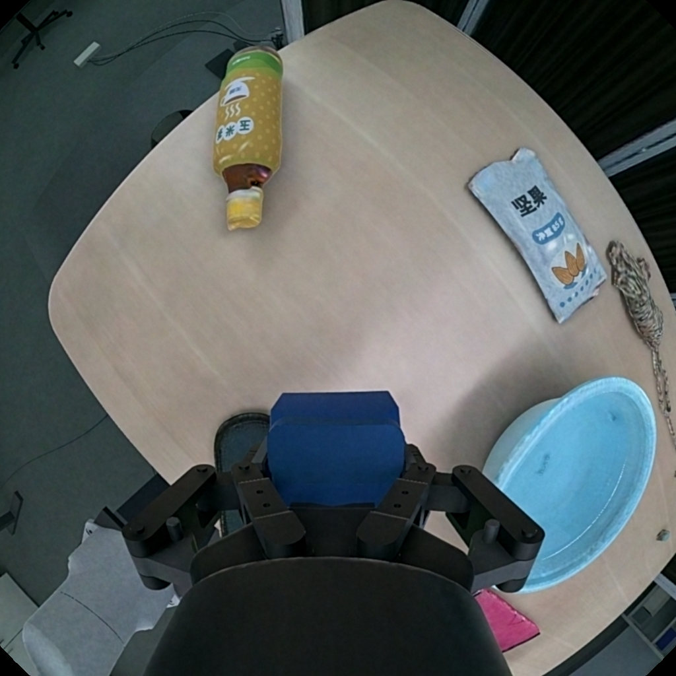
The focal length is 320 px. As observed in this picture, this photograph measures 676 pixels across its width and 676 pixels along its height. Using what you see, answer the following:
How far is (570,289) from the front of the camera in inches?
11.02

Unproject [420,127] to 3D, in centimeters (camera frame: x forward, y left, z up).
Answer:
(28.7, -9.1, 23.4)

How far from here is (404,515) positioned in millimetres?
86

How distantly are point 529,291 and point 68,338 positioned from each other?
0.56 m

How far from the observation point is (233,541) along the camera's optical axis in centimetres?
7.9

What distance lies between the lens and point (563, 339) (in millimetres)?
304

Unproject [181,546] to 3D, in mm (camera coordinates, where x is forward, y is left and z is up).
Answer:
(79, 52, -69)

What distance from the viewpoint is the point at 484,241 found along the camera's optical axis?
296mm

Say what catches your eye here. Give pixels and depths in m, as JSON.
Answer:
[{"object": "yellow tea bottle", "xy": [241, 119], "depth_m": 0.226}]

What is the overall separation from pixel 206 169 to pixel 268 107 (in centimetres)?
10.0

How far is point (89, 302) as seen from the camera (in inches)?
11.65

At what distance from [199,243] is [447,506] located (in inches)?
12.23

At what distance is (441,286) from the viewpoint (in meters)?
0.30

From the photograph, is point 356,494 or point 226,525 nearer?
point 356,494

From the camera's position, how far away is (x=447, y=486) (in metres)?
0.12

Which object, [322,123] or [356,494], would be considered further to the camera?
[322,123]

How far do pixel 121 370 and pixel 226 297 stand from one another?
15.8 centimetres

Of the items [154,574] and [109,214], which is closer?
[154,574]
